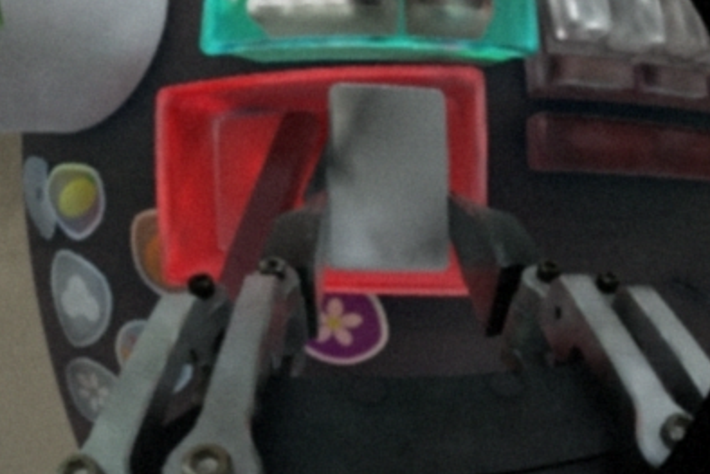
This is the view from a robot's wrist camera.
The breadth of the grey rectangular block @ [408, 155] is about 4.0cm.
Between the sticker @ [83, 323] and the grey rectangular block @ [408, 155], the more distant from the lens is the sticker.
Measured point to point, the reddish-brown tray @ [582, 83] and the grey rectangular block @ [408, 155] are 10.0cm apart.
